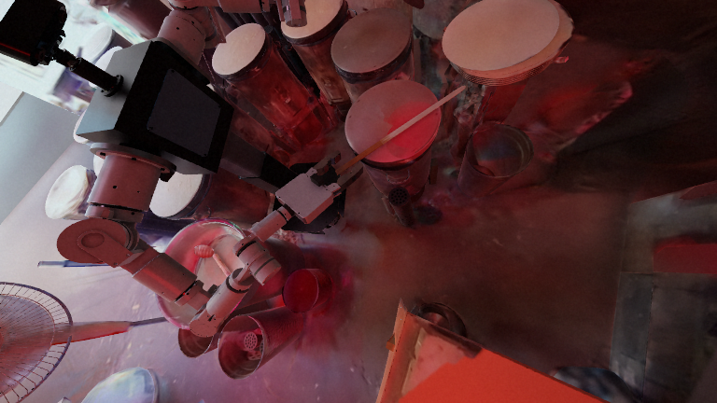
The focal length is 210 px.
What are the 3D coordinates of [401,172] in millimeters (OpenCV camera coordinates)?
(182, -123, 878)

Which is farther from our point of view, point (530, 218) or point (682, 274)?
point (530, 218)

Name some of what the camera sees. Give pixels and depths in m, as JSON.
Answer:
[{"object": "long wooden stick", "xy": [338, 172], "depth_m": 0.842}, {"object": "pale round disc", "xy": [502, 24], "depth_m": 0.815}, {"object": "dark bucket", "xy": [499, 148], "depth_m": 1.241}]

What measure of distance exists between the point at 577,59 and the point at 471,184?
50.28 inches

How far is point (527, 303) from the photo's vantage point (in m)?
1.21

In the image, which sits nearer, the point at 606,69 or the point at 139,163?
the point at 139,163

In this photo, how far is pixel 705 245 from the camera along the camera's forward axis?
2.692ft

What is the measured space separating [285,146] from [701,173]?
2.62 m

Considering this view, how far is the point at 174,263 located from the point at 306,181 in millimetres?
488

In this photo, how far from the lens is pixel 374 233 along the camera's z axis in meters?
1.56

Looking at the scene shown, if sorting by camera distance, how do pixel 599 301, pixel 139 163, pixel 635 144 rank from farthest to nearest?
pixel 635 144
pixel 599 301
pixel 139 163

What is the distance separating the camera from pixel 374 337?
4.508 ft

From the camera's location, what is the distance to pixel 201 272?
1174 mm

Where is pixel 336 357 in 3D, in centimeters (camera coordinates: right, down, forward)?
(-14.7, 104.8, 140.3)

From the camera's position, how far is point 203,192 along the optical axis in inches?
41.65

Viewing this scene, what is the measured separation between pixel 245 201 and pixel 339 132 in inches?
39.58

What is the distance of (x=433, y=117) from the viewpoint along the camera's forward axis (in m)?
0.80

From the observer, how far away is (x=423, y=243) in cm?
144.2
